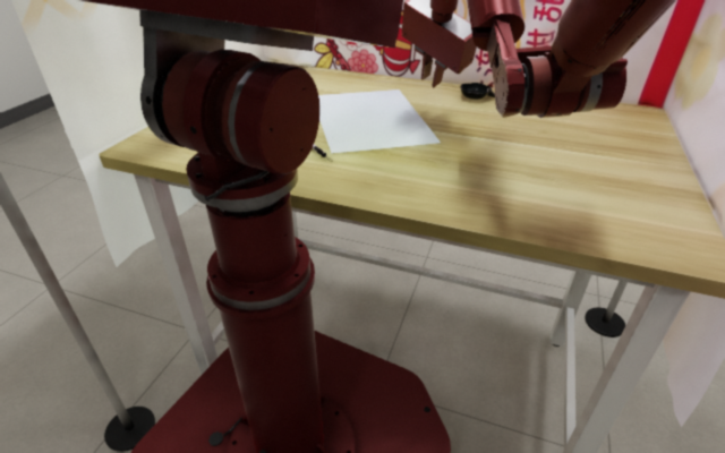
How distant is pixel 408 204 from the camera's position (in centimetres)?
69.9

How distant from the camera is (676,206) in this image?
2.279 ft

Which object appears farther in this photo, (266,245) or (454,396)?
(454,396)

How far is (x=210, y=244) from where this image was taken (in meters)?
1.810

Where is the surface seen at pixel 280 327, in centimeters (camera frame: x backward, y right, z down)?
(-61.4, -10.9, 13.5)

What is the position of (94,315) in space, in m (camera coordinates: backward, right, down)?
(-1.508, -0.875, 0.290)

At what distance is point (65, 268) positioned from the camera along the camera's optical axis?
169.1cm

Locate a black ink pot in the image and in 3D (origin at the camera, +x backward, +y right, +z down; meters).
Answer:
(471, 92), at (-1.065, 0.252, -0.310)

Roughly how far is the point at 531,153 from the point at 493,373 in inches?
29.40

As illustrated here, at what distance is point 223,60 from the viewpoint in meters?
0.447

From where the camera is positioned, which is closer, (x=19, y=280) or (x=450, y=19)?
(x=450, y=19)

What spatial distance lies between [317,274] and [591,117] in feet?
3.386

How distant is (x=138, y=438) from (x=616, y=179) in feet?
4.004

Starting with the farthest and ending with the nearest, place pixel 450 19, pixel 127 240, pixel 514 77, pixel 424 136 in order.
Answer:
pixel 127 240, pixel 424 136, pixel 450 19, pixel 514 77

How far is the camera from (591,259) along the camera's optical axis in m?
0.605

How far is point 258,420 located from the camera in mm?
743

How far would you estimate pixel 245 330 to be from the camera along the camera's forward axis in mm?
609

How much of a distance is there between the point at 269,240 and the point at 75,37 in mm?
520
